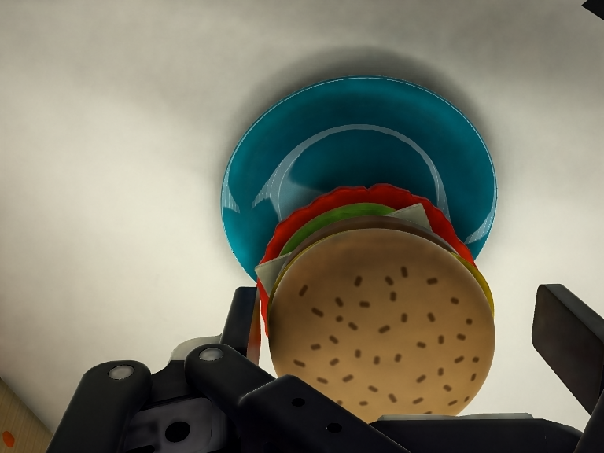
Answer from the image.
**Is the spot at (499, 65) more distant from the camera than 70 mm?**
yes

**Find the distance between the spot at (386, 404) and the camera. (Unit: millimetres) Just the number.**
140

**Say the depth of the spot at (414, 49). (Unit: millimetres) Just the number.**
166

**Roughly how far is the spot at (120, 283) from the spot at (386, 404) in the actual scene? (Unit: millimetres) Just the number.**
125

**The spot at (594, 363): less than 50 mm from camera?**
no

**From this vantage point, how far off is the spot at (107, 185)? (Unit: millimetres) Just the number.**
189

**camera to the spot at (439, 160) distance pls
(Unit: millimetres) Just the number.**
181

